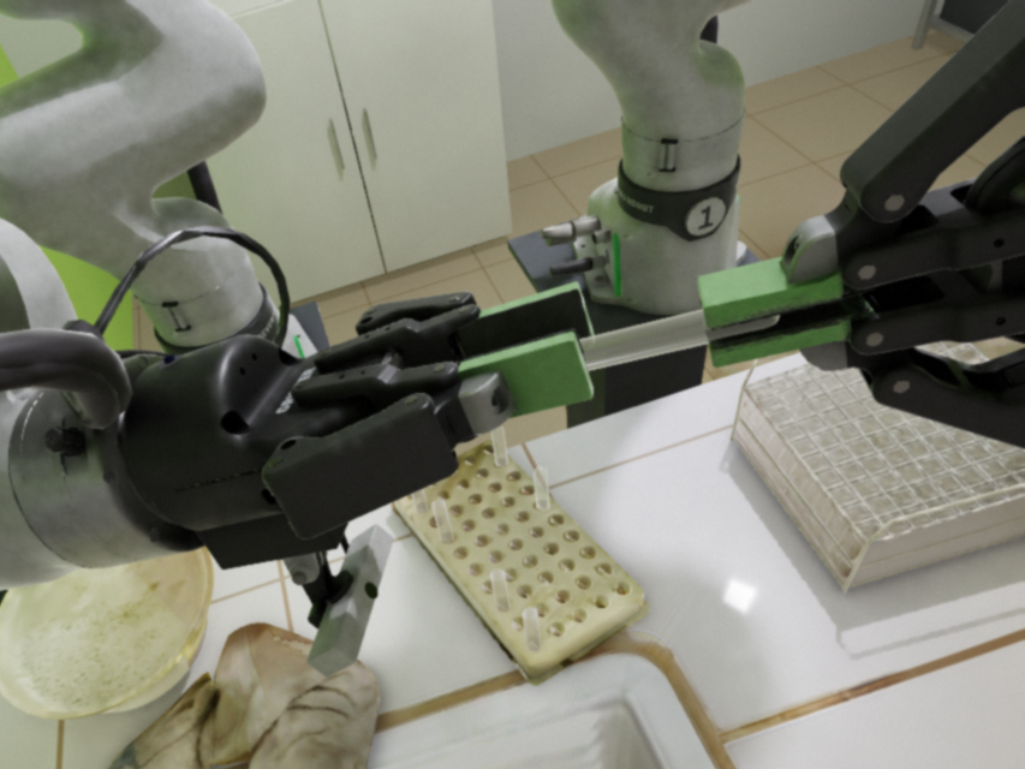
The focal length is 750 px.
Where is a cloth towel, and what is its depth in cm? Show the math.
Position in the image: (326, 721)
Endpoints: (138, 735), (376, 720)
Size in the image = √((376 − 138)² + (735 − 720)²) = 238 px
Actual size ≈ 19.4 cm
Distance = focal length × actual size / size in the image = 750 × 19.4 / 238 = 61.1 cm
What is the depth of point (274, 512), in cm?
30.0
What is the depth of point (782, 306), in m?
0.23
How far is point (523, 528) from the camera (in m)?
0.66
